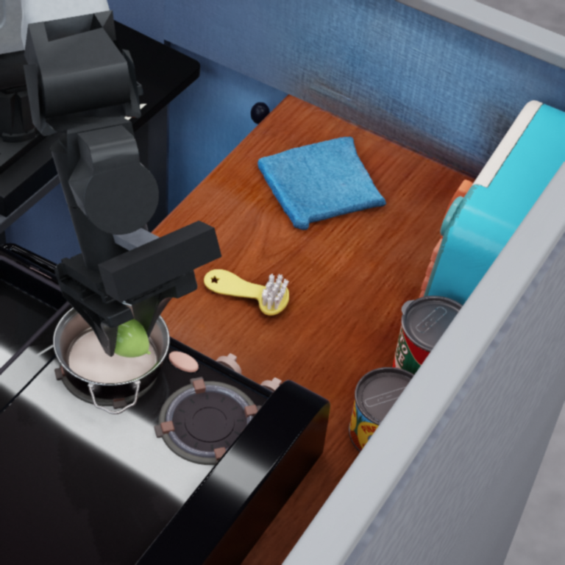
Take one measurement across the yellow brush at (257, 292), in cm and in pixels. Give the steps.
Physical size: about 7.9 cm
Opposite edges: (209, 289), (288, 295)
Size in the image = sqrt((288 - 209)^2 + (295 - 289)^2) = 79 px
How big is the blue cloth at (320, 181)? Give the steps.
Physical size: about 10.7 cm
Opposite edges: (275, 196), (365, 168)
Size in the image = sqrt((365 - 275)^2 + (196 - 168)^2) = 94 px
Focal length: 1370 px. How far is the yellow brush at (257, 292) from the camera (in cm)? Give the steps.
Distance from the camera = focal length * physical size / size in the image = 1370 * 7.9 / 79 = 137.0 cm
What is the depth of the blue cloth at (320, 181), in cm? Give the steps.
Distance from the camera = focal length * physical size / size in the image = 1370 * 10.7 / 94 = 155.9 cm
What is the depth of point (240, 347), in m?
1.326
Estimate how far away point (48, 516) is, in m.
1.123
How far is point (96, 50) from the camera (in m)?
1.046
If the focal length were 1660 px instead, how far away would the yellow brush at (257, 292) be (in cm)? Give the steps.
Distance from the camera = focal length * physical size / size in the image = 1660 * 7.9 / 79 = 166.0 cm
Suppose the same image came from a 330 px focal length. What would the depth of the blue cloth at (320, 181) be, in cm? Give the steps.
Distance from the camera = focal length * physical size / size in the image = 330 * 10.7 / 94 = 37.6 cm
